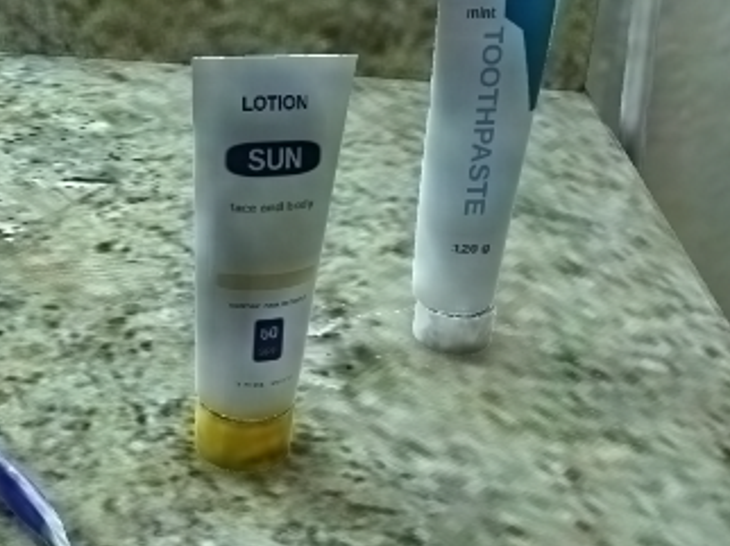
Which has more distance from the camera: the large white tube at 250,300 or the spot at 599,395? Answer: The spot at 599,395
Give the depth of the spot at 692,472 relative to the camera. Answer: 626 millimeters
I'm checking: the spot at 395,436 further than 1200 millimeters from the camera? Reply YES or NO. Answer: NO
